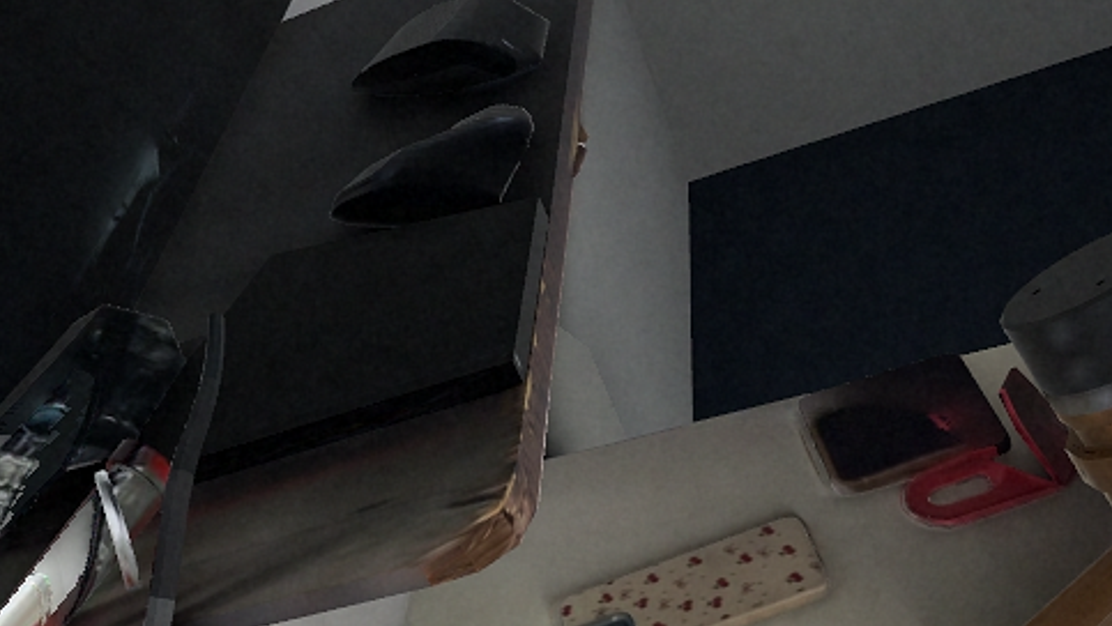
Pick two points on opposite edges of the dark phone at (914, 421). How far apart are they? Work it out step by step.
True span ≈ 11.3 cm
Endpoints: (817, 451), (987, 400)
Span in pixels = √((987 − 817)² + (451 − 400)²) = 177 px
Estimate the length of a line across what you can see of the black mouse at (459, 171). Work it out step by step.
True span ≈ 7.7 cm
Endpoints: (349, 225), (529, 138)
Span in pixels = √((529 − 349)² + (225 − 138)²) = 200 px
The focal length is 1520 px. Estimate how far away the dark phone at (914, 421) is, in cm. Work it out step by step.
Depth = focal length × true span / span in pixels = 1520 × 11.3 / 177 = 97.0 cm
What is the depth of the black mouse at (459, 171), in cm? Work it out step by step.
Depth = focal length × true span / span in pixels = 1520 × 7.7 / 200 = 58.5 cm
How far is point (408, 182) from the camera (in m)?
0.571
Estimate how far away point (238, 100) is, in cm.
80.2
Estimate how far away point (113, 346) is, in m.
0.549
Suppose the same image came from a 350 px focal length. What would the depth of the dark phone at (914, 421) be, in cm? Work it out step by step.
Depth = focal length × true span / span in pixels = 350 × 11.3 / 177 = 22.3 cm
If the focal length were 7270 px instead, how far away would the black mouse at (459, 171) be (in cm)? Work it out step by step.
Depth = focal length × true span / span in pixels = 7270 × 7.7 / 200 = 279.9 cm
